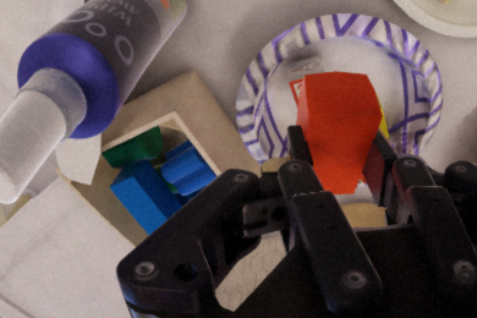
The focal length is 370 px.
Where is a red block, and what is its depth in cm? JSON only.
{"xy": [327, 107], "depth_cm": 14.1}
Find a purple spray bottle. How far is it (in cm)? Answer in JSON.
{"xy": [65, 69], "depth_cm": 12.8}
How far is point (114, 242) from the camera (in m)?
0.340
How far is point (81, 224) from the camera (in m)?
0.315
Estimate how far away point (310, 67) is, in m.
0.261
